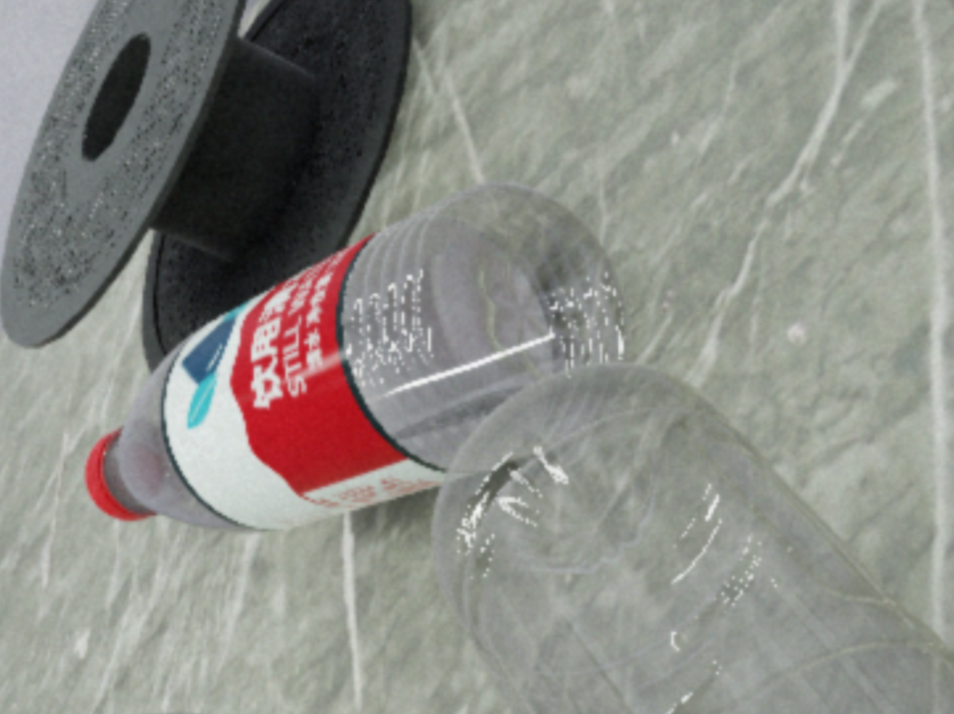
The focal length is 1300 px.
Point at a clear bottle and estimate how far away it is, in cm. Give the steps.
Position in the image: (239, 437)
Endpoints: (302, 272), (419, 488)
Span in the image = √((419 − 302)² + (488 − 272)²) = 246 px
True span ≈ 6.0 cm
Depth = focal length × true span ÷ span in the image = 1300 × 6.0 ÷ 246 = 31.7 cm
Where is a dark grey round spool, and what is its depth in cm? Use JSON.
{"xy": [286, 162], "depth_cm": 49.2}
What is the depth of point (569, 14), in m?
0.388
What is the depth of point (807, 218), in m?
0.280
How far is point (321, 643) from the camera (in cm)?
37.2
